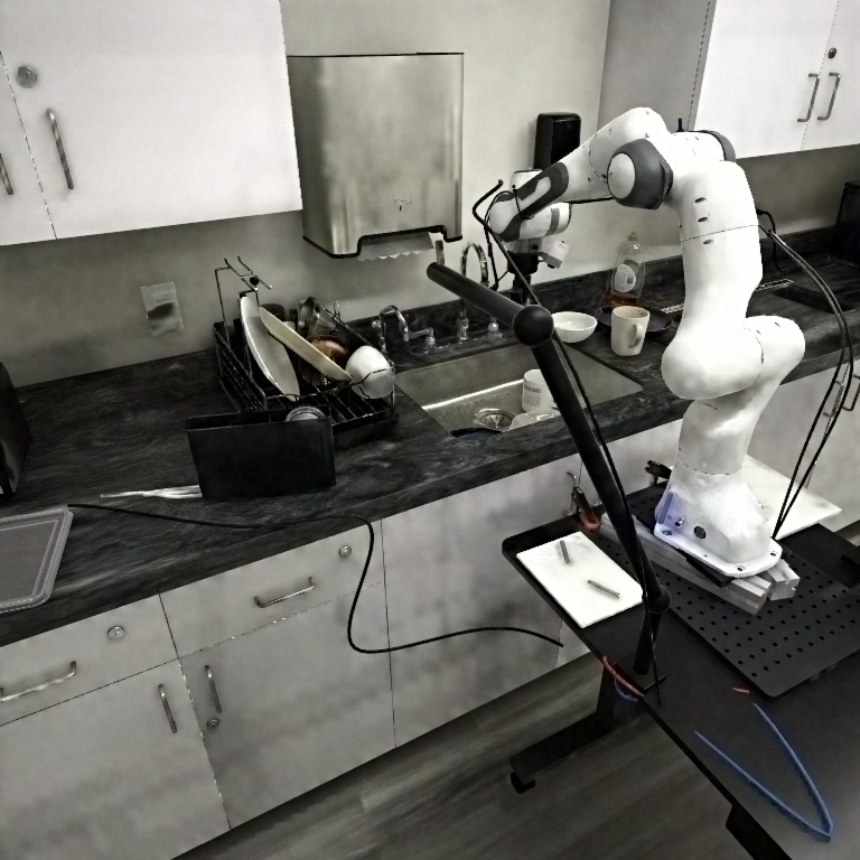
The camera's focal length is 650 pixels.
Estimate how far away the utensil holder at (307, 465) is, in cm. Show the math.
True span: about 24.2 cm
Opposite edges: (192, 458), (333, 446)
Apparent span = sqrt((333 - 192)^2 + (458 - 446)^2) = 142 px
Distance = focal length * true span / apparent span = 650 * 24.2 / 142 = 110.8 cm
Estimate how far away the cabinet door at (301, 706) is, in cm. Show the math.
True span: about 39.5 cm
Opposite edges: (205, 743), (390, 673)
Apparent span = sqrt((390 - 205)^2 + (743 - 673)^2) = 198 px
Distance = focal length * true span / apparent span = 650 * 39.5 / 198 = 129.7 cm
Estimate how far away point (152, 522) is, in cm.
114.2
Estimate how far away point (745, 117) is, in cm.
158.8
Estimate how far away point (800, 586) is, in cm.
113.9
